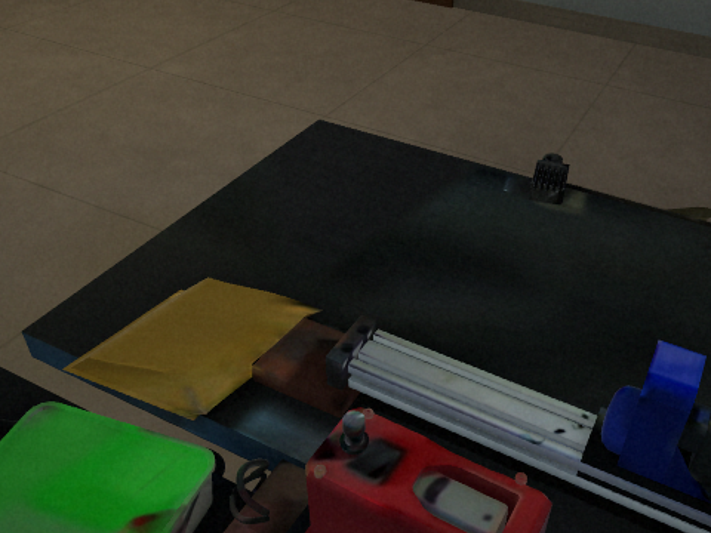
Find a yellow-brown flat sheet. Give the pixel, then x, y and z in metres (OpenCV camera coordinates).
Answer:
(188, 378), at (-0.105, 0.072, 0.468)

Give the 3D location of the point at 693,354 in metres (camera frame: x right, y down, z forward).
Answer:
(0.170, 0.045, 0.340)

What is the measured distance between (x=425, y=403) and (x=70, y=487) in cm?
19.6

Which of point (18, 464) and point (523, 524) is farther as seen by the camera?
point (18, 464)

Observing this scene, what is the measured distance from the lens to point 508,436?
0.399 metres

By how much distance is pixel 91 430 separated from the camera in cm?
41.6

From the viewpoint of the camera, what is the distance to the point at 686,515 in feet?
1.178

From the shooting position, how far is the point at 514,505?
303 millimetres

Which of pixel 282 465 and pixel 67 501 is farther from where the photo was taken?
pixel 282 465

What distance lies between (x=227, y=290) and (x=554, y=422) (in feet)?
0.855

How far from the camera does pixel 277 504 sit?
397mm

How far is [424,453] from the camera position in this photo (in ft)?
1.037

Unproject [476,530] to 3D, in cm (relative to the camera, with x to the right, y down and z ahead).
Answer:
(5.0, 10.9, 29.0)

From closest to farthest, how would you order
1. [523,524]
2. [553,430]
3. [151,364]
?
[523,524]
[553,430]
[151,364]

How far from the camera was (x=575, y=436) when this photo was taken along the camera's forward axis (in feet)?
1.293

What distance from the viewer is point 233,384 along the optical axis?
1.549ft

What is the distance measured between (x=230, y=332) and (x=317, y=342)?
0.060m

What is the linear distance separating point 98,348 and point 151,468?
5.85 inches

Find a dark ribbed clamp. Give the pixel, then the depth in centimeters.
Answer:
(556, 171), 66.8 centimeters
